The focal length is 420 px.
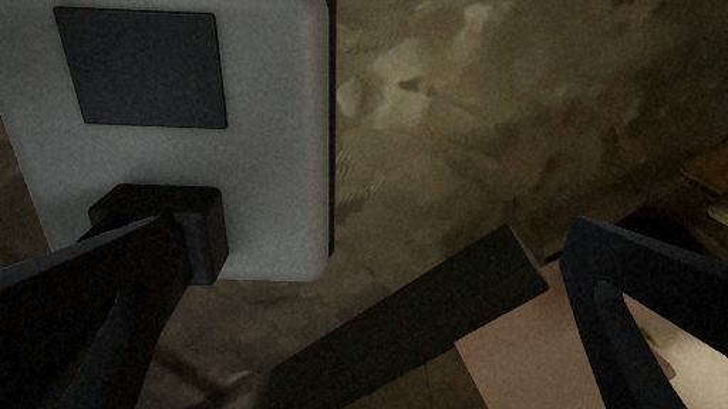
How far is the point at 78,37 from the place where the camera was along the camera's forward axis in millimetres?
533

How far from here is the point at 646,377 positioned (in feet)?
0.246

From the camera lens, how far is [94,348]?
0.078m

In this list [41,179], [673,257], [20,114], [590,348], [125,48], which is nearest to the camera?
[673,257]

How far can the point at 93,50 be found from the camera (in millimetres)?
541

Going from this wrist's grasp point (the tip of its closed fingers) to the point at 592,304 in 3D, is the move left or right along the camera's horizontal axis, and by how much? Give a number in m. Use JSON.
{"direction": "right", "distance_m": 0.044}

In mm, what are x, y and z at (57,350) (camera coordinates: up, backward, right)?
(-122, -352, -256)

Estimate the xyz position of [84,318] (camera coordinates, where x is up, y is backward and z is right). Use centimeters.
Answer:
(-10.5, -38.5, -25.5)

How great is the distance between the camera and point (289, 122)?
592mm

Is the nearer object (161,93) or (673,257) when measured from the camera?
(673,257)

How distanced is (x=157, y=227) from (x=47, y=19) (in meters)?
0.615

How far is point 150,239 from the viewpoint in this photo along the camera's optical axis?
0.279ft

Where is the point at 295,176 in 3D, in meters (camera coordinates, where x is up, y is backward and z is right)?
(0.041, -0.631, -0.103)

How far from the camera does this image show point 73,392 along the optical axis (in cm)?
7.4

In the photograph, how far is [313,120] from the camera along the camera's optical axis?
596 mm

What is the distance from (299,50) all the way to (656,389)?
0.545 metres

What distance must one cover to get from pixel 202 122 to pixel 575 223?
0.575 metres

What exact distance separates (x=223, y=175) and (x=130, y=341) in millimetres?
579

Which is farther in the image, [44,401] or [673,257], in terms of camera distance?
[44,401]

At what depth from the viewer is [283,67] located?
1.826 ft

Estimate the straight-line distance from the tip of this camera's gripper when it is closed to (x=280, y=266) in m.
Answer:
0.635

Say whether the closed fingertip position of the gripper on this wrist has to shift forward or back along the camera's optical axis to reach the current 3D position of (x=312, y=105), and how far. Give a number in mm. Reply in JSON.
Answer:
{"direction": "forward", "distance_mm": 490}

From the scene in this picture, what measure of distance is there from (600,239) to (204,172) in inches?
24.34

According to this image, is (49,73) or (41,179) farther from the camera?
(41,179)

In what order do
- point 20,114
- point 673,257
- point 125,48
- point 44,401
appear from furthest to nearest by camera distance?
point 20,114
point 125,48
point 44,401
point 673,257

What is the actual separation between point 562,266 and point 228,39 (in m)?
0.544

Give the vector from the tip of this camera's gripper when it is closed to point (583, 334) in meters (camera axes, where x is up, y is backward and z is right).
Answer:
(-0.019, 0.008, 0.044)
